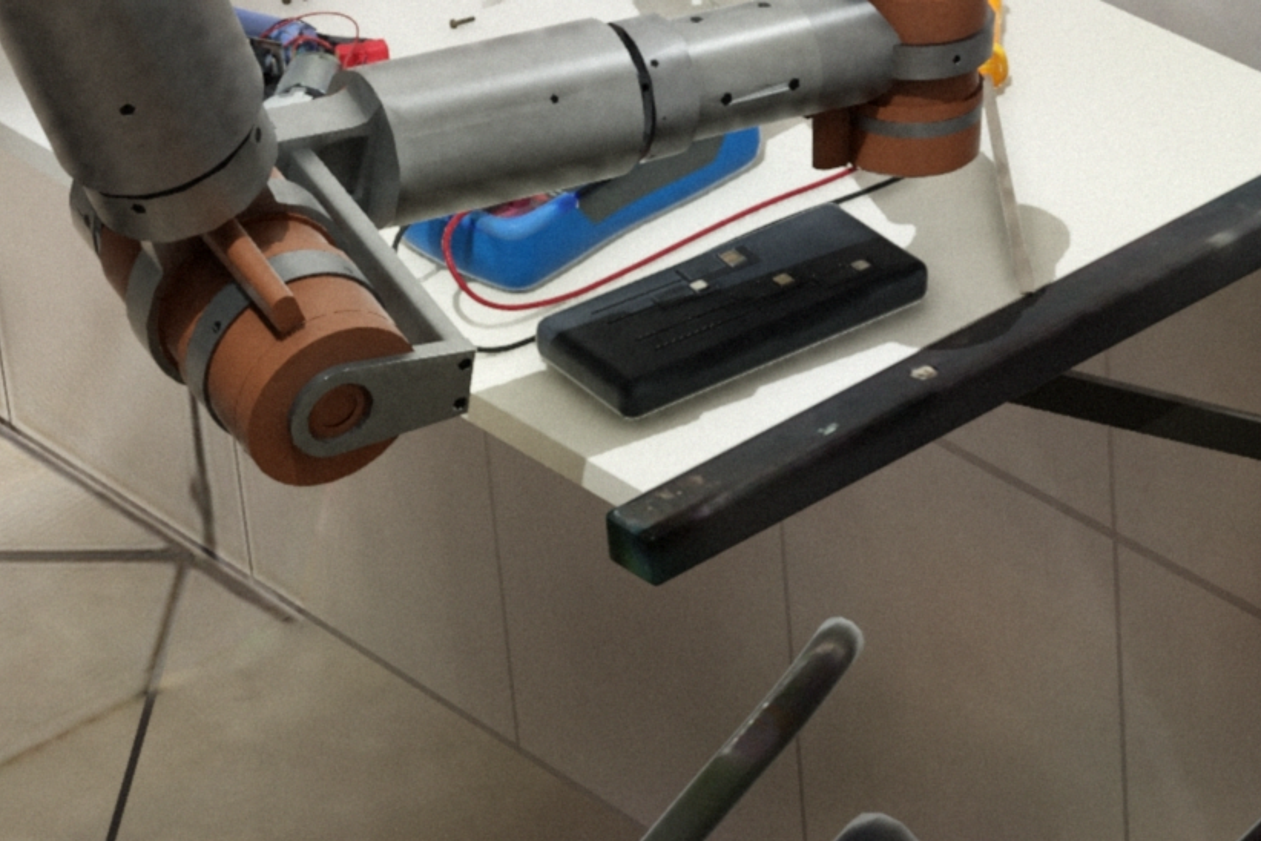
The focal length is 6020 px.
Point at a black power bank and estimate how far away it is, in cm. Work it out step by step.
Location: (773, 300)
Edges: (567, 376), (896, 244)
Size in pixels = sqrt((896 - 567)^2 + (376 - 244)^2) = 354 px
Actual size: about 14.4 cm
Depth = focal length * actual size / size in pixels = 6020 * 14.4 / 354 = 244.9 cm
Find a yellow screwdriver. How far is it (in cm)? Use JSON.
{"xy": [997, 69], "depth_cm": 245.9}
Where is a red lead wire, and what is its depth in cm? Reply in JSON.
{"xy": [821, 181], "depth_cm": 241.5}
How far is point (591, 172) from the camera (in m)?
2.137
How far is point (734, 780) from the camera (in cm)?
216.9
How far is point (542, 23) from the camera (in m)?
2.554
